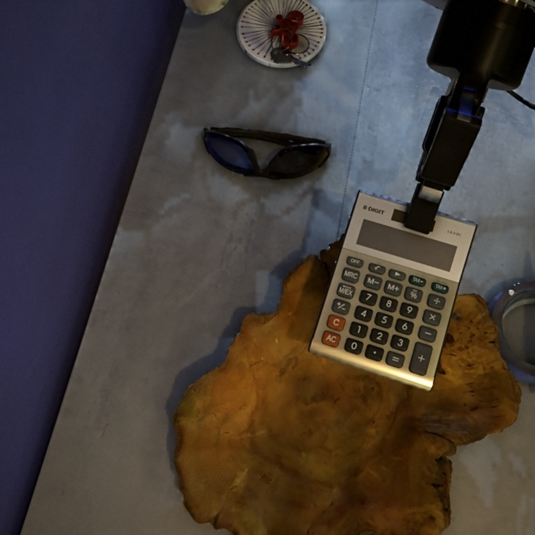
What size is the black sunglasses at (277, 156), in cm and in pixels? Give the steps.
Physical span ≈ 13.0 cm
Edges: (204, 147), (326, 162)
Apparent span = √((326 − 204)² + (162 − 147)²) = 123 px
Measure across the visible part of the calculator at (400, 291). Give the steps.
Physical span ≈ 10.2 cm
Edges: (332, 271), (453, 307)
Apparent span = √((453 − 332)² + (307 − 271)²) = 126 px
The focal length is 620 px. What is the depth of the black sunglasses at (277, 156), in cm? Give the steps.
Distance from the camera = focal length × physical span / apparent span = 620 × 13.0 / 123 = 65.5 cm
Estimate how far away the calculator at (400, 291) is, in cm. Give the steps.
Distance from the camera = focal length × physical span / apparent span = 620 × 10.2 / 126 = 50.2 cm
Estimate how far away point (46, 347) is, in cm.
55.1
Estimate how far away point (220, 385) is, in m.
0.54
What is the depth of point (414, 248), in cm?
51.1
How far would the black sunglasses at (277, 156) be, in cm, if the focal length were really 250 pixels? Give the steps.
Distance from the camera = focal length × physical span / apparent span = 250 × 13.0 / 123 = 26.4 cm
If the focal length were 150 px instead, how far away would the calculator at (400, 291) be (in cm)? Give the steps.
Distance from the camera = focal length × physical span / apparent span = 150 × 10.2 / 126 = 12.1 cm
